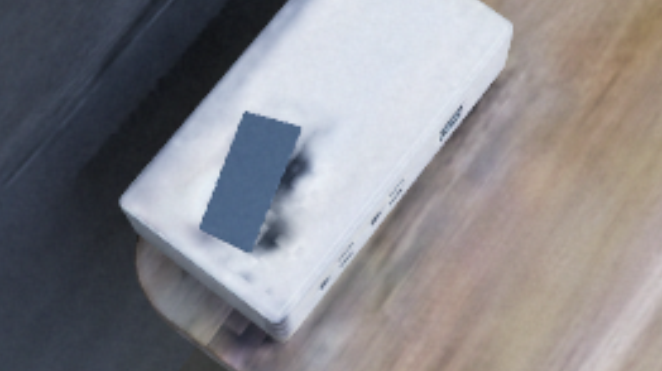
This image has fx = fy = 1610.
How far does the camera sit from the spot at pixel (440, 104)?
57.1 cm
From the camera's point of view, how much farther is the spot at pixel (13, 316) than the white power outlet box @ (344, 150)?
13.5 cm
How far does the spot at pixel (547, 200) lie from the point of view of this shot?
61.1 cm
Is it more than 120 cm from the camera to the spot at pixel (195, 8)?
nope
In this picture, how far from the camera is the spot at pixel (322, 311)?
60.2 cm
how far the white power outlet box @ (344, 150) from the spot at pixel (13, 316)
20.5 cm
